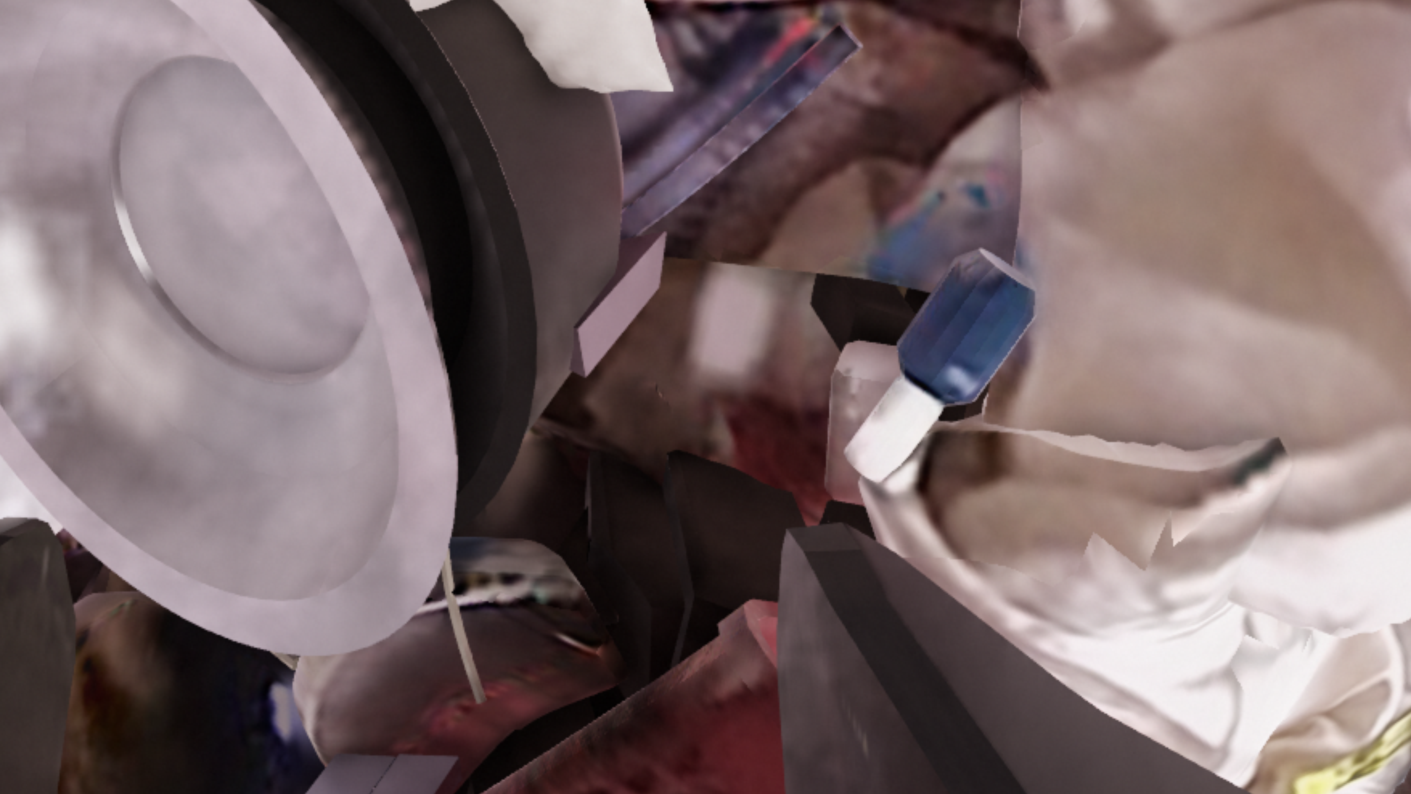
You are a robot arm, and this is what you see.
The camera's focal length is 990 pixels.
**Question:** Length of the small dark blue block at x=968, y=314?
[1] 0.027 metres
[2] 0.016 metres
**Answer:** 1

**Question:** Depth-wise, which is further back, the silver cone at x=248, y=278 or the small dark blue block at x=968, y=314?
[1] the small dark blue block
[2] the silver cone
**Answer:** 2

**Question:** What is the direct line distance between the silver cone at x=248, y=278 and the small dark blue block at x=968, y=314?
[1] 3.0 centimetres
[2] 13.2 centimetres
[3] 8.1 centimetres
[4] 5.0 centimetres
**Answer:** 2

